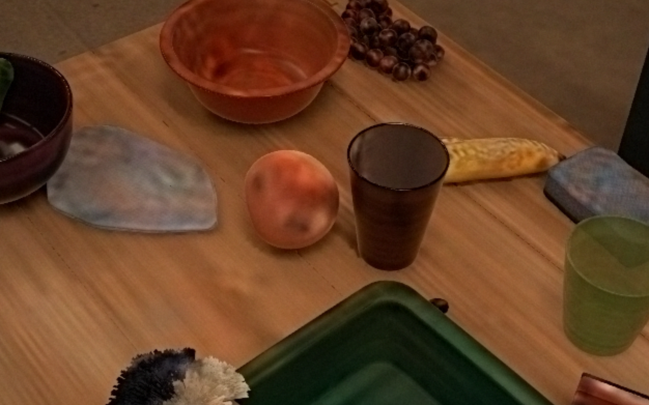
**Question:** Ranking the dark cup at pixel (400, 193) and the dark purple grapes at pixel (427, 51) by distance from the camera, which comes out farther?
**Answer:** the dark purple grapes

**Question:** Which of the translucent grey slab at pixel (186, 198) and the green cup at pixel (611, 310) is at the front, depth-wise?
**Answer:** the green cup

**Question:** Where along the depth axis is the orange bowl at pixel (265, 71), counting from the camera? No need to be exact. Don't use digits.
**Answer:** one hundred two centimetres

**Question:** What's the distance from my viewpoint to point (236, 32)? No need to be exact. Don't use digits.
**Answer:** one hundred three centimetres

